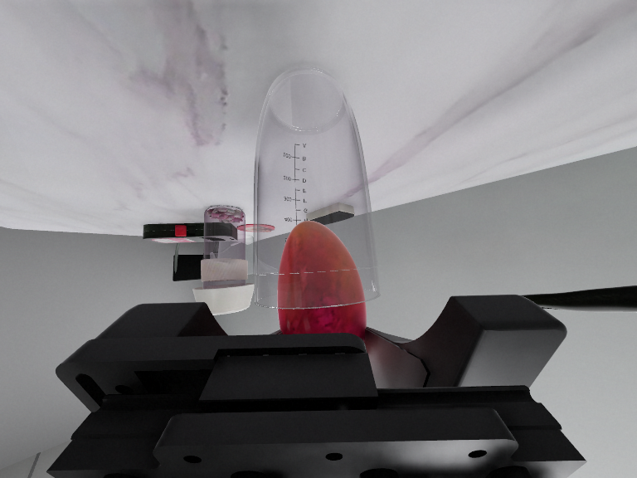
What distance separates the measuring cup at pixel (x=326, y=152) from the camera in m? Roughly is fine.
0.11 meters
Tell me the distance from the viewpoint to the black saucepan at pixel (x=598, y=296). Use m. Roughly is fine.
0.13 meters
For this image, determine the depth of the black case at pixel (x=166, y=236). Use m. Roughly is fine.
0.50 meters
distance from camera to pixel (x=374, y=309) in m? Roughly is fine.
1.25 meters
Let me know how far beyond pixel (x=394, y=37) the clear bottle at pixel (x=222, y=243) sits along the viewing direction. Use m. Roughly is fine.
0.26 meters
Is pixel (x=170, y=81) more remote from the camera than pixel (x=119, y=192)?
no
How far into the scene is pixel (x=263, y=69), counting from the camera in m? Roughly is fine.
0.13 meters
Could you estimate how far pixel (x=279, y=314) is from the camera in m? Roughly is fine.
0.13 meters
